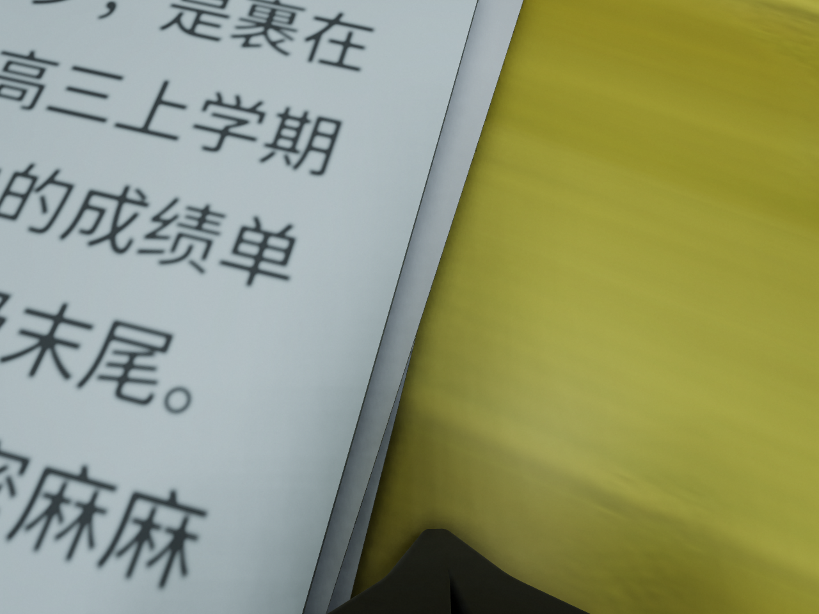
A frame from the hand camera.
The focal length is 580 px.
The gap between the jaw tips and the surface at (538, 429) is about 3.1cm.
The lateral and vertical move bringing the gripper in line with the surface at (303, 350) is 2.4cm to the left and 3.4cm up.
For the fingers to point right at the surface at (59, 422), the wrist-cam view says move up.
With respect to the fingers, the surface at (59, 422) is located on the left.
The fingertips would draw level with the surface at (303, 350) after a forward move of 1.4cm.
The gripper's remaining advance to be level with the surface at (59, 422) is 0.8cm.
